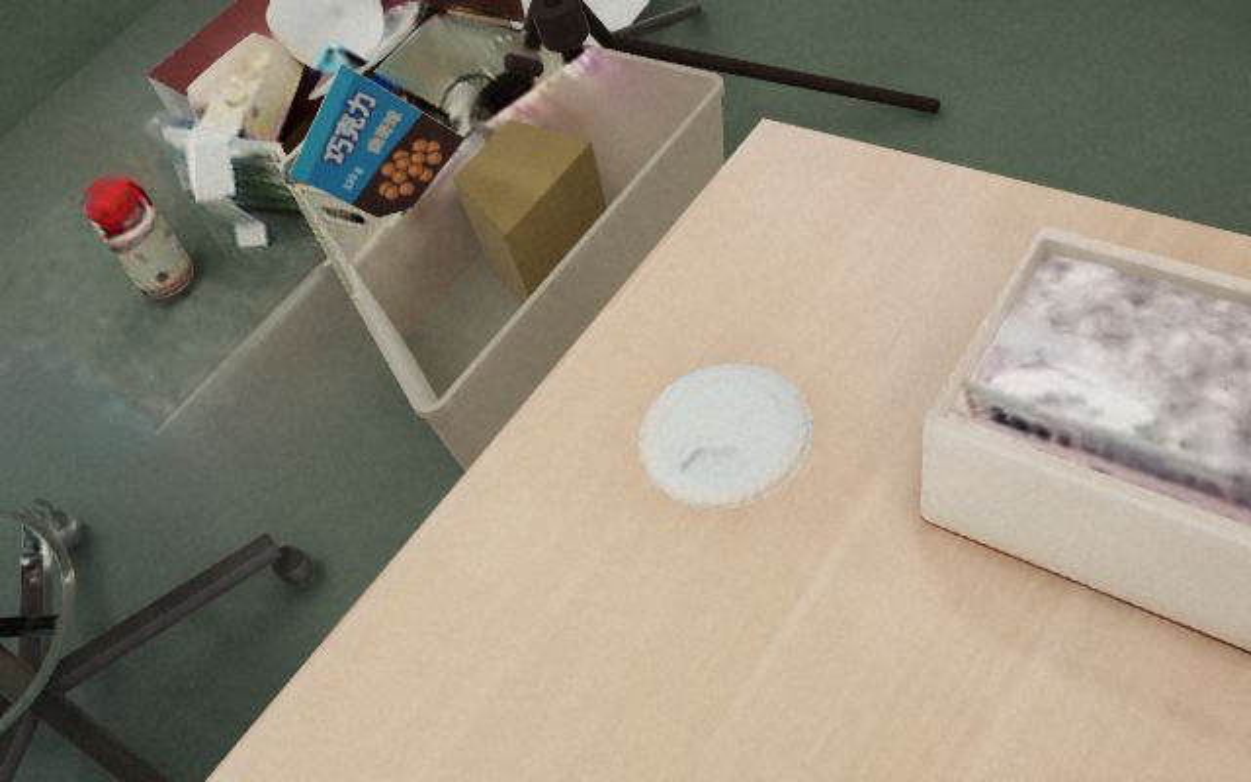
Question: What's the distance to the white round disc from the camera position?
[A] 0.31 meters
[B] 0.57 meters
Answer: [B]

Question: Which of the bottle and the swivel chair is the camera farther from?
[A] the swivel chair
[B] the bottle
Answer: [B]

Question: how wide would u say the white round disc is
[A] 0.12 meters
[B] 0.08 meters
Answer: [B]

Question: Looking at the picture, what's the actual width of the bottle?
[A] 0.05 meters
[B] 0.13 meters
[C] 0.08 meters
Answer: [C]

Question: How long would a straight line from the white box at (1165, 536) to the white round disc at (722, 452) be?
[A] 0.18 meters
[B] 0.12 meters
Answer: [A]

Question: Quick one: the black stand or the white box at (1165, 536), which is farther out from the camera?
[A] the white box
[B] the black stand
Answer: [B]

